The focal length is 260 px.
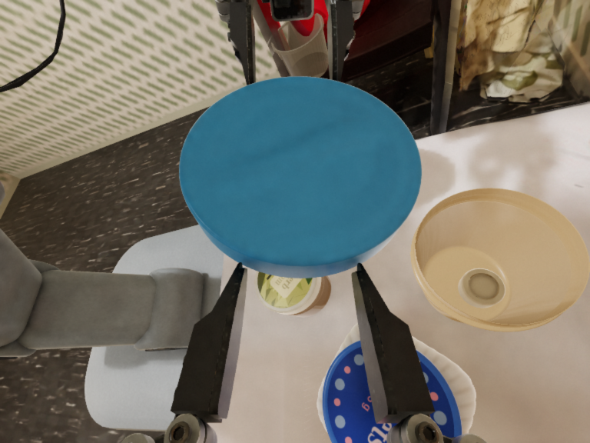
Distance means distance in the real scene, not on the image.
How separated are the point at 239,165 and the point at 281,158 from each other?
23 mm

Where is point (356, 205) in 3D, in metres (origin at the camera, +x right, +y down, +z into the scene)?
(0.030, -0.008, 0.128)

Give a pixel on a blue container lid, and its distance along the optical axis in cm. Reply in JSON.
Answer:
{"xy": [274, 183], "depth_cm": 13.4}

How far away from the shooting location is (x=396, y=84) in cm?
112.8

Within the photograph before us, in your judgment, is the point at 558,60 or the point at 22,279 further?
the point at 558,60

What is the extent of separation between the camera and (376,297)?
10.6 centimetres

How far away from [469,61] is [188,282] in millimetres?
1166

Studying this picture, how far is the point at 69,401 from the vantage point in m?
1.10

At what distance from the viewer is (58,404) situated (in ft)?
3.68

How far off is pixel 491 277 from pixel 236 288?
346mm

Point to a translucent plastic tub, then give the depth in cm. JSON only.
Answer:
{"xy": [304, 51], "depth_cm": 64.3}

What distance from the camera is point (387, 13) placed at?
711mm

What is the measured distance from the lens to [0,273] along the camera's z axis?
400 mm

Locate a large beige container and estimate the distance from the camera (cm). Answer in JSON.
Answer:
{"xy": [502, 227], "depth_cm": 29.9}

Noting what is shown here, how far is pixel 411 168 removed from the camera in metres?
0.14

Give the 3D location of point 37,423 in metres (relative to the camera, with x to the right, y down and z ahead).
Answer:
(-1.098, 0.859, 1.121)

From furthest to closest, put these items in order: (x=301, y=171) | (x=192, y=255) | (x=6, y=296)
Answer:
1. (x=192, y=255)
2. (x=6, y=296)
3. (x=301, y=171)

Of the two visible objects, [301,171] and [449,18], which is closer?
[301,171]

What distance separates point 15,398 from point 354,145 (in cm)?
192.3

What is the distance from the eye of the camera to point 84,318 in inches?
23.00
